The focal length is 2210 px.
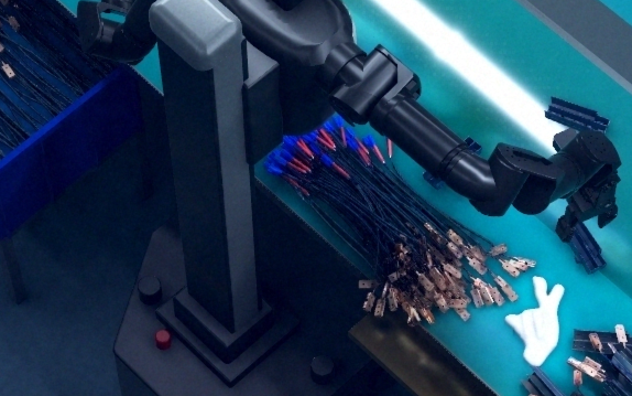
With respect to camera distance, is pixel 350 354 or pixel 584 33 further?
pixel 350 354

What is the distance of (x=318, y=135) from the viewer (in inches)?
180.63

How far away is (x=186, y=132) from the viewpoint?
4181mm

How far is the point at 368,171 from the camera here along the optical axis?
4.56 meters

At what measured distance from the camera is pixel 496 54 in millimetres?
4719

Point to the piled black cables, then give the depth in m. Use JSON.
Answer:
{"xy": [448, 280], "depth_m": 4.383}

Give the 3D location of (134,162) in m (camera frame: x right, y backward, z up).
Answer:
(-0.434, -5.291, 0.084)

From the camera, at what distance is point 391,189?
455.6cm

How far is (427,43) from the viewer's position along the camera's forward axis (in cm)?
473.5

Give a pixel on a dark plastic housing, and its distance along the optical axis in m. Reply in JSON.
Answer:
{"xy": [579, 247], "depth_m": 4.482}

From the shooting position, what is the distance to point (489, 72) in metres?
4.70

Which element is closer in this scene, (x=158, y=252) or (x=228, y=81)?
(x=228, y=81)

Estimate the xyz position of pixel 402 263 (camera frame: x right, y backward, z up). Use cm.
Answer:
(17.5, -446.6, -13.1)

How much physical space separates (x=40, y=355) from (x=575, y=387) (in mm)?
1459

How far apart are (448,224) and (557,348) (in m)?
0.35

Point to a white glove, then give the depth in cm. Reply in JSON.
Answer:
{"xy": [535, 325], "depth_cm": 438.0}

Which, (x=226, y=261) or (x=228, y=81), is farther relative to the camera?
(x=226, y=261)

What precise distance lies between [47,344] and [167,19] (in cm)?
156.3

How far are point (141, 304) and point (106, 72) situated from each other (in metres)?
0.53

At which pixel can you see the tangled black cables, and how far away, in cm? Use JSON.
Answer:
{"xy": [454, 255], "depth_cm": 443.0}

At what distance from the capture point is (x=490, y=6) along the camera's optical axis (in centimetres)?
478.2

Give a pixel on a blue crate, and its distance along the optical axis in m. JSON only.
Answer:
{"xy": [34, 182], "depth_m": 4.944}
